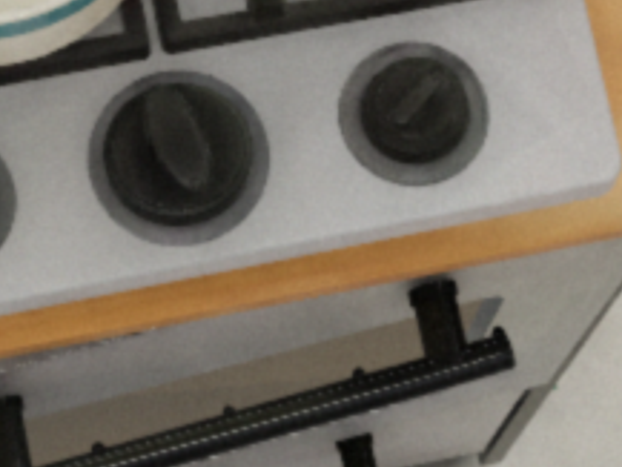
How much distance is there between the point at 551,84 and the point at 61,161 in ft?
0.540

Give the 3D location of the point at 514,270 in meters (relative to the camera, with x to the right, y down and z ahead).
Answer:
(0.073, 0.013, 1.040)

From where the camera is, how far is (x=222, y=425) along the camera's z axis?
99.9cm

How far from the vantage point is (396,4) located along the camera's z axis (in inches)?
37.55

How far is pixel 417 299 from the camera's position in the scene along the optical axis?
3.331ft

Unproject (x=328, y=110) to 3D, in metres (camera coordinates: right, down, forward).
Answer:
(0.006, -0.041, 0.952)

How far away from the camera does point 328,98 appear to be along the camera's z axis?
0.953 m

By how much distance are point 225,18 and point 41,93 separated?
6.5cm

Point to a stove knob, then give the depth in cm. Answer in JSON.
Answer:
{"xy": [147, 144], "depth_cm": 93.2}

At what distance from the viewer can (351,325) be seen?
3.449ft

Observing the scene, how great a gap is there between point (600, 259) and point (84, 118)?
8.73 inches

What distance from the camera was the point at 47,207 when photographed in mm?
938

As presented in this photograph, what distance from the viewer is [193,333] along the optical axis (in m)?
0.985

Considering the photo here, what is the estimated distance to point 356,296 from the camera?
1.006 meters
